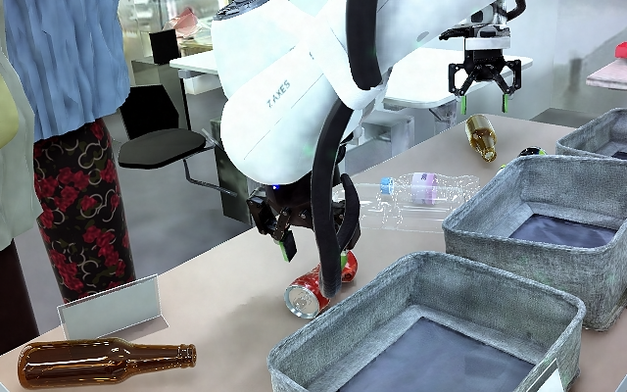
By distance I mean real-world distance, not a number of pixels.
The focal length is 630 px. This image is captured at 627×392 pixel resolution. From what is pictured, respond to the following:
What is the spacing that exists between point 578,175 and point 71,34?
1.247 meters

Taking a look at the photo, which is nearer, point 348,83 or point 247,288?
point 348,83

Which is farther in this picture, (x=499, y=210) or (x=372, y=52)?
(x=499, y=210)

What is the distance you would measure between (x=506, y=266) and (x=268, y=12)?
0.436 meters

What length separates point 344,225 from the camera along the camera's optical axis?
70.4 centimetres

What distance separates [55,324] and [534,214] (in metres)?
1.953

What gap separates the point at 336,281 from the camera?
0.549 m

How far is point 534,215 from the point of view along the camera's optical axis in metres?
1.020

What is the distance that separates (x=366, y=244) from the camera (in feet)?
3.217

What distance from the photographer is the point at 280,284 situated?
0.892 m

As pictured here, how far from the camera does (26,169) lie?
102.1 centimetres

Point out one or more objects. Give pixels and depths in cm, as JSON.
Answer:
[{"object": "brown glass bottle", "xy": [110, 368], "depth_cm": 69.1}, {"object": "sign", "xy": [130, 318], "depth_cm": 81.4}]

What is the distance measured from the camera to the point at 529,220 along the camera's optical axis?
3.300 feet

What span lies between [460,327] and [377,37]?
1.463 feet

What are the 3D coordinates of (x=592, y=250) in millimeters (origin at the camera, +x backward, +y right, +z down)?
(-709, 314, 61)

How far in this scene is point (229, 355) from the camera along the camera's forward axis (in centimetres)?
75.5

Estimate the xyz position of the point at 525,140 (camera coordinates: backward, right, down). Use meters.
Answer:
(-1.349, 0.454, -0.119)

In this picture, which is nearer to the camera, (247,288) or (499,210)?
(247,288)
